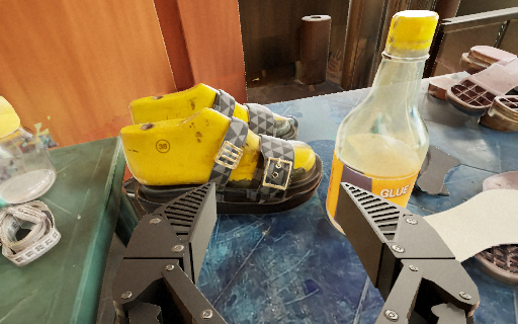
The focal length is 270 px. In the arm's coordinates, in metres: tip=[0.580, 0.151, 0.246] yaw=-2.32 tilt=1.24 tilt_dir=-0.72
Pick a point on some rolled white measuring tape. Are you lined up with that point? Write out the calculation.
Rolled white measuring tape: pixel (36, 247)
Going straight down, the gripper lands at: (280, 297)
Error right in the image ≈ -0.305 m
Error up in the image ≈ 0.067 m
Image right, in the arm's axes = (cos(yaw), sin(yaw)) = (cos(-2.32), sin(-2.32)) = (-0.681, -0.732)
Image up, in the arm's axes = (-sin(yaw), cos(yaw)) = (0.732, -0.681)
Move = error right * image right + error up * image up = -0.305 * (-0.681, -0.732) + 0.067 * (0.732, -0.681) = (0.257, 0.178) m
Target = tip + move = (0.580, 0.151) + (0.257, 0.178) = (0.837, 0.329) m
Length of the move = sqrt(0.257^2 + 0.178^2) = 0.313 m
Lined up (within 0.02 m)? 0.313 >= 0.02, so no
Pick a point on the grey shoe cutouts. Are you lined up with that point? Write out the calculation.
Grey shoe cutouts: pixel (433, 179)
Going straight down, the gripper lands at: (280, 297)
Error right in the image ≈ 0.237 m
Error up in the image ≈ 0.163 m
Image right, in the arm's axes = (cos(yaw), sin(yaw)) = (cos(-2.32), sin(-2.32)) = (-0.681, -0.732)
Image up, in the arm's axes = (-sin(yaw), cos(yaw)) = (0.732, -0.681)
Move = error right * image right + error up * image up = 0.237 * (-0.681, -0.732) + 0.163 * (0.732, -0.681) = (-0.042, -0.284) m
Target = tip + move = (0.580, 0.151) + (-0.042, -0.284) = (0.538, -0.133) m
Length of the move = sqrt((-0.042)^2 + (-0.284)^2) = 0.287 m
Lined up (within 0.02 m)? 0.287 >= 0.02, so no
